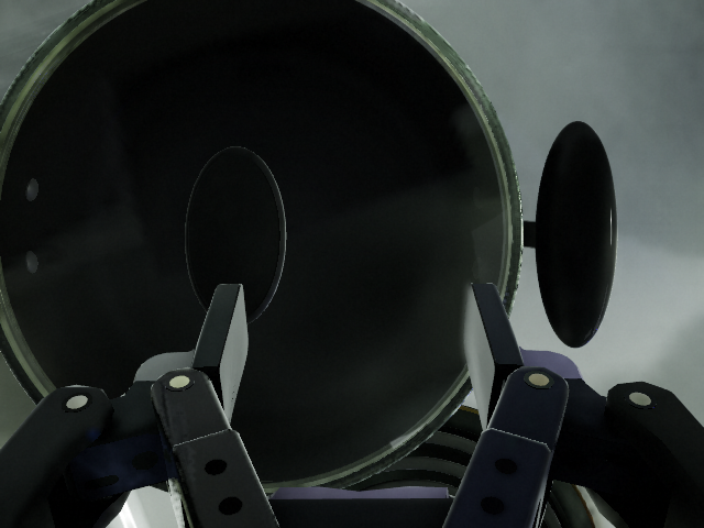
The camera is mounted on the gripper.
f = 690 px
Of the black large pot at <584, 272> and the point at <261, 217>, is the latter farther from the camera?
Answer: no
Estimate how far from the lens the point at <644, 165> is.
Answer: roughly 0.419 m
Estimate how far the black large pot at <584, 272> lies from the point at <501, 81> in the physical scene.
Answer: roughly 0.162 m
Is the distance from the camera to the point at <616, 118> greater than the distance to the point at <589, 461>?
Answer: yes
